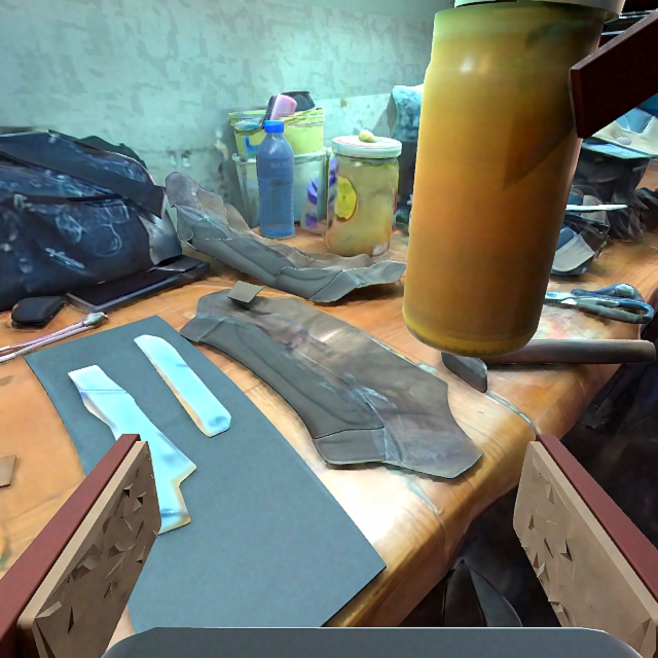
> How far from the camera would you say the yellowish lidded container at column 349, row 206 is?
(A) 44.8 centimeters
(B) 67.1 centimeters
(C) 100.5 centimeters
(B) 67.1 centimeters
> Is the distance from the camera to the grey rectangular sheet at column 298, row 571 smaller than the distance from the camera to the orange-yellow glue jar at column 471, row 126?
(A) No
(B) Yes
(A) No
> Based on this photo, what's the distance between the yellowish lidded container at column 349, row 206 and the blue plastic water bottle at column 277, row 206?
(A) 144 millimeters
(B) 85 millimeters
(A) 144 millimeters
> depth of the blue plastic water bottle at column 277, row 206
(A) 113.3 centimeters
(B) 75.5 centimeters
(B) 75.5 centimeters
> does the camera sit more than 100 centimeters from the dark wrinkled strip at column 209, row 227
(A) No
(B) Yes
(A) No
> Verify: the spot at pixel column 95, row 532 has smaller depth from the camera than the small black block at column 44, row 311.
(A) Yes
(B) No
(A) Yes
